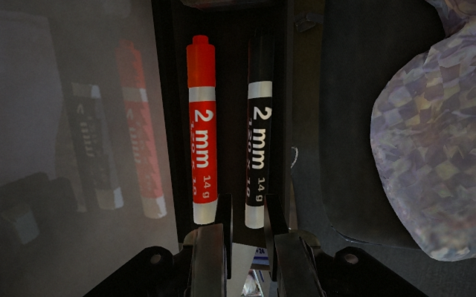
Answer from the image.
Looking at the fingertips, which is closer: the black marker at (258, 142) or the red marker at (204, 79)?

the black marker

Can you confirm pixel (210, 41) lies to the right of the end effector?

no

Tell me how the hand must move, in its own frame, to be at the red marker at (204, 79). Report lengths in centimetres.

left: 2.5 cm, up: 6.1 cm, forward: 4.5 cm

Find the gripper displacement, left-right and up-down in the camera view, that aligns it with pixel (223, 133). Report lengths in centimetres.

left: 1.6 cm, up: 2.4 cm

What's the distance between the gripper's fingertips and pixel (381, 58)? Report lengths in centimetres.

22.9 cm

